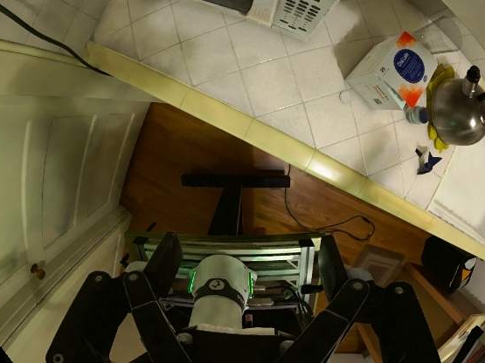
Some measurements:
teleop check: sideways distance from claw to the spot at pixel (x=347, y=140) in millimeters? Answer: right by 193
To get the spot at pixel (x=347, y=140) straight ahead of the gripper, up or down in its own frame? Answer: down
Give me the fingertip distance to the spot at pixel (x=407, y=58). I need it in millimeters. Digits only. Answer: 408
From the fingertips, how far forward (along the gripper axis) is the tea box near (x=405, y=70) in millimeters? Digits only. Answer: 257
